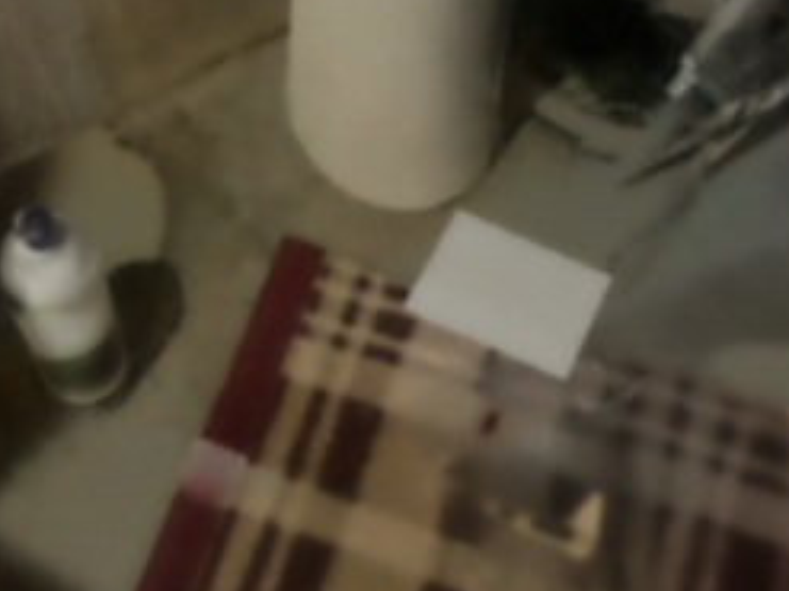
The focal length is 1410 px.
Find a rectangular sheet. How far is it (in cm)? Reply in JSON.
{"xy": [557, 311], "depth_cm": 123.7}
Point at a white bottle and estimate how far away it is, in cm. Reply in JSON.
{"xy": [59, 343], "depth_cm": 108.5}
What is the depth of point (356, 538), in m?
1.152
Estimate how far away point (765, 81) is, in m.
1.218
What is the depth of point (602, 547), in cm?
114.0
